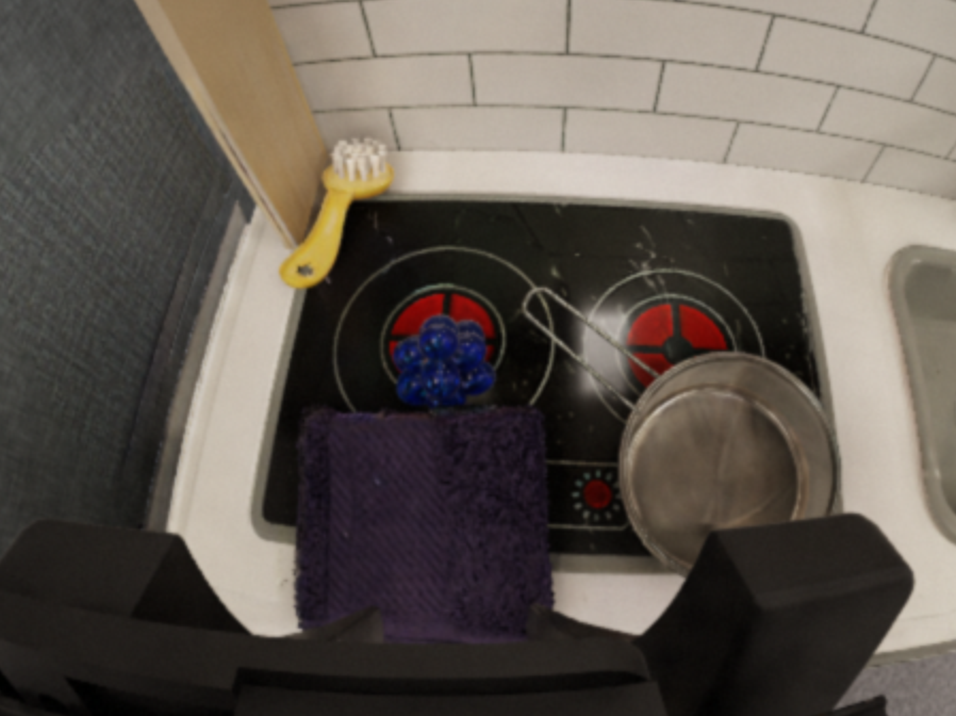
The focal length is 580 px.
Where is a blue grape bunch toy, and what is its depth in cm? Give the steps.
Location: (443, 373)
Opposite edges: (437, 315), (448, 404)
Size in the image = sqrt((448 - 437)^2 + (404 - 315)^2) = 90 px
Real size: about 3.9 cm
Distance from the camera = focal length * real size / size in the image = 580 * 3.9 / 90 = 25.1 cm
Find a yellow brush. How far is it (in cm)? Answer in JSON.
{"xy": [350, 184], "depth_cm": 30.6}
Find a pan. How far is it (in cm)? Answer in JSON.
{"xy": [748, 437], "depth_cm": 24.9}
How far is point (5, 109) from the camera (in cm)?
20.0
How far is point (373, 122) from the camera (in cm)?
31.7
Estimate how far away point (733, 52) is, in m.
0.246
